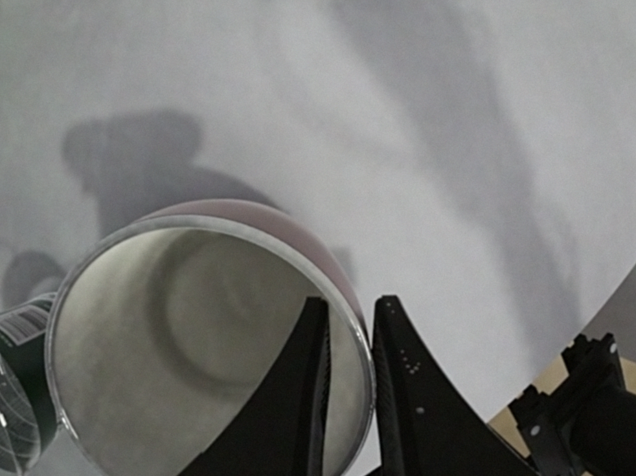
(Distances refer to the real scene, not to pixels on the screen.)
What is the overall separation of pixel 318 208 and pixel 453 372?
0.394 feet

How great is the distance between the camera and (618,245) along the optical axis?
0.198m

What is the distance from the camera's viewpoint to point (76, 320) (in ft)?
0.258

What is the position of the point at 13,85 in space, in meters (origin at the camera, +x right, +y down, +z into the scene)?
(-0.190, -0.094, 0.152)

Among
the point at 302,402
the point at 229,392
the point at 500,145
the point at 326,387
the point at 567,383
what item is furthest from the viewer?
the point at 567,383

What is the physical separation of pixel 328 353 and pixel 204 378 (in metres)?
0.091

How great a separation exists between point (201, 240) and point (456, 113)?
14.8cm

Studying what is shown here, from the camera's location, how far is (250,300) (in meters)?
0.151

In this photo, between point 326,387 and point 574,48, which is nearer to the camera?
point 326,387

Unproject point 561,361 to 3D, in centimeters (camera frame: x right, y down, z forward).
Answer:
(88.3, 45.1, 103.9)

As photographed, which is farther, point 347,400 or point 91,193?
point 91,193

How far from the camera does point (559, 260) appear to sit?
191 millimetres

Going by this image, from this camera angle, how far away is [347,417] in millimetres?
90

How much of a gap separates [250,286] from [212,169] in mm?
61

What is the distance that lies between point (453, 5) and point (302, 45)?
0.100 m

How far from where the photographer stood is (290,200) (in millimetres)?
173

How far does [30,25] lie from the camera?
0.150 m

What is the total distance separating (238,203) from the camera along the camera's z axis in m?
0.093

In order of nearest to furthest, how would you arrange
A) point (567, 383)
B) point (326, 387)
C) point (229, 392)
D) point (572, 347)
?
point (326, 387) → point (229, 392) → point (567, 383) → point (572, 347)

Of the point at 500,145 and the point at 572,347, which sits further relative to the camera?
the point at 572,347

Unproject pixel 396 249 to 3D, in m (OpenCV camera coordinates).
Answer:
(0.040, 0.006, 0.179)

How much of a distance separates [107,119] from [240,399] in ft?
0.510

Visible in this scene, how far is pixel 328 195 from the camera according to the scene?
175mm
